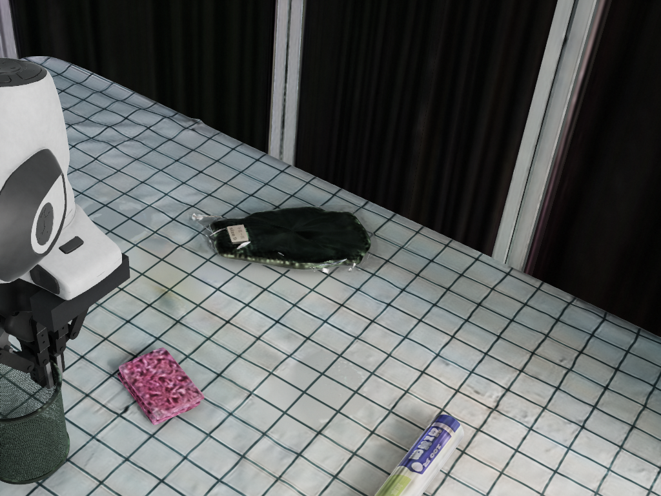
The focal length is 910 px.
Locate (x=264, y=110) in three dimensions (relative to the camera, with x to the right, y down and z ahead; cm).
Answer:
(-13.2, -27.7, 183.5)

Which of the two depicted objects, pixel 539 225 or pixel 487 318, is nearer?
pixel 487 318

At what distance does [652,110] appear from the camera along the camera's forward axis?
1.152 m

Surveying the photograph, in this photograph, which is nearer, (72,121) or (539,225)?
(539,225)

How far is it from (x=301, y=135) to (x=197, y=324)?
2.531ft

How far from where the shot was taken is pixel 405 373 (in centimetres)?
109.5

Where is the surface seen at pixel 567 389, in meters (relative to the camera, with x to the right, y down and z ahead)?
(0.285, 0.170, 1.096)

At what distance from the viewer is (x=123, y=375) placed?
1.036 metres

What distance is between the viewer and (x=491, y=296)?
121.7cm

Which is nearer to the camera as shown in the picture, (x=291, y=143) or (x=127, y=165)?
(x=127, y=165)

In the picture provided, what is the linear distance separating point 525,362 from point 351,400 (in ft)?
0.760

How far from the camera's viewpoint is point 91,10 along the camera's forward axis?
69.66 inches

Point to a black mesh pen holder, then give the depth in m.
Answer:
(26,462), 0.881 m

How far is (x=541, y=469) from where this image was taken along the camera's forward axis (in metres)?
1.000

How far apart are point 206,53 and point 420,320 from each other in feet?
2.801

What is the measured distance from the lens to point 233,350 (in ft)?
3.617

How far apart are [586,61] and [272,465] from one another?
1.985ft

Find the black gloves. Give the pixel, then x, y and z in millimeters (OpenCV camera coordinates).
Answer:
(314, 243), at (-23, -7, 1243)

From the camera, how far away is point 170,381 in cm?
103.1
